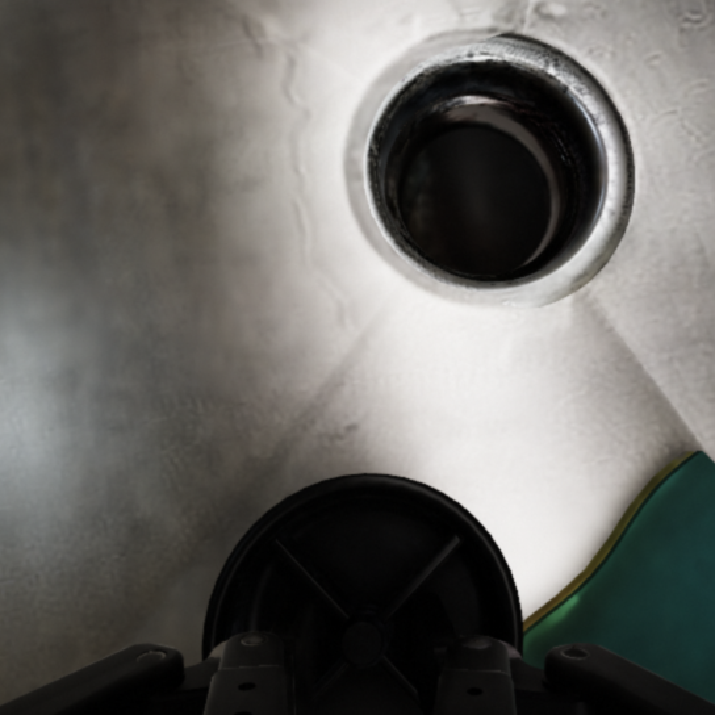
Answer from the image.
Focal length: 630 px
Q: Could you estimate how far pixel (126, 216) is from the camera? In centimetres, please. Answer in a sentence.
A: Pixel (126, 216) is at a depth of 24 centimeters.
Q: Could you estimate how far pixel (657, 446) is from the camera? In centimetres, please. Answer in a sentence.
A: Pixel (657, 446) is at a depth of 23 centimeters.
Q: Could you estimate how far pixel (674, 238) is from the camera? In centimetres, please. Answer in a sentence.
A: Pixel (674, 238) is at a depth of 24 centimeters.
